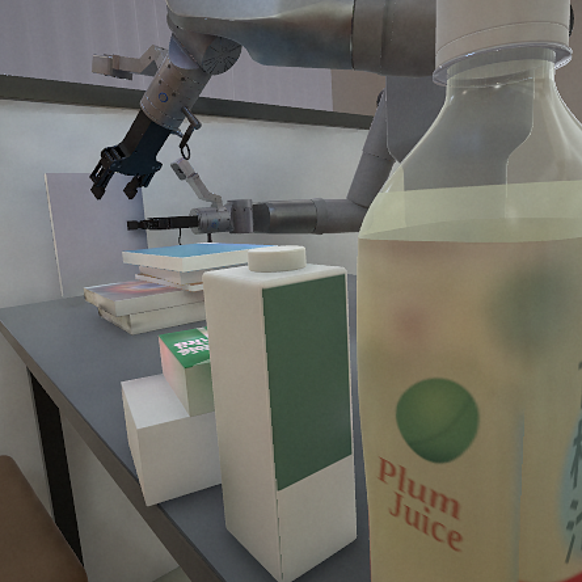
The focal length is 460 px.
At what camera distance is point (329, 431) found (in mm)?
203

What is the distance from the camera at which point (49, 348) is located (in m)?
0.59

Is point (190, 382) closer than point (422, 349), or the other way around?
point (422, 349)

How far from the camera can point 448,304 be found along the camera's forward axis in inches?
4.07

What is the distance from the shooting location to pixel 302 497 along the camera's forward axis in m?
0.20

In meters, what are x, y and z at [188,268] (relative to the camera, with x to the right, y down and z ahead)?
(-0.140, -0.031, 0.628)

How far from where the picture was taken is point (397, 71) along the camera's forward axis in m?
0.51

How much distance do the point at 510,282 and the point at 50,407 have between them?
0.99 metres

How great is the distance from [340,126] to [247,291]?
4.334ft

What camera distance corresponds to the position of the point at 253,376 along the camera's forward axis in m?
0.19

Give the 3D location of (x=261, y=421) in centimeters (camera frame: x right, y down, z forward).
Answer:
(-1.2, 5.3, 18.8)

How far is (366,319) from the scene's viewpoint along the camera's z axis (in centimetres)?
12.3

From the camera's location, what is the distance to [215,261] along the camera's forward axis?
65.4 cm

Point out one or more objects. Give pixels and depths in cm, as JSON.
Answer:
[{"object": "blue book", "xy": [186, 257], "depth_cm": 62.5}]

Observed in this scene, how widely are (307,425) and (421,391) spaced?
91 mm

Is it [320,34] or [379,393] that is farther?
[320,34]

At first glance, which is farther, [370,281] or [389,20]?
[389,20]

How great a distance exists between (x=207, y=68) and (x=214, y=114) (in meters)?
0.60
